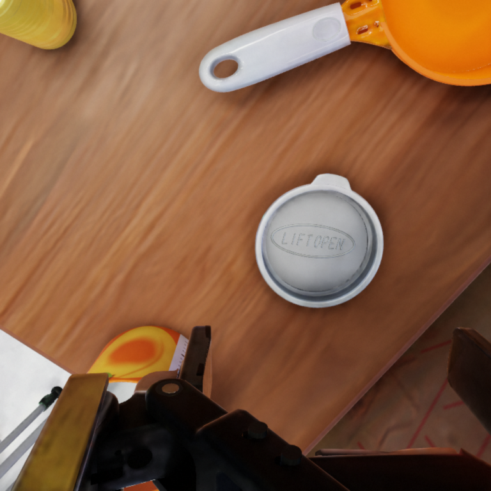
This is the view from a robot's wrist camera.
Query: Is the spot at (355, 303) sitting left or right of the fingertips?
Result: Right.
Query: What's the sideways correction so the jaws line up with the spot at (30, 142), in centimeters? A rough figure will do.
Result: Left: 14 centimeters.
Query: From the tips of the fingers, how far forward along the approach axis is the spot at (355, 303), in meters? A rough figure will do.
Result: About 0.07 meters.
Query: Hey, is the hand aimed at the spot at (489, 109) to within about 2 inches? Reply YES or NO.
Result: NO.
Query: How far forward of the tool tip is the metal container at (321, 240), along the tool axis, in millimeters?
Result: About 69 millimeters.
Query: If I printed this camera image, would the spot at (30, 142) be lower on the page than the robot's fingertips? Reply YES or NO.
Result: NO.
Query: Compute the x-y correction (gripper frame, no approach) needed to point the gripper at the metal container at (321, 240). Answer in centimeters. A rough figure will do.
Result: Right: 1 centimeter, up: 2 centimeters.
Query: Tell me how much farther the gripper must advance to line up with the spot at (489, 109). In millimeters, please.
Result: About 70 millimeters.
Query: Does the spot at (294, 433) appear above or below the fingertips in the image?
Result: In the image, the spot at (294, 433) is below the fingertips.
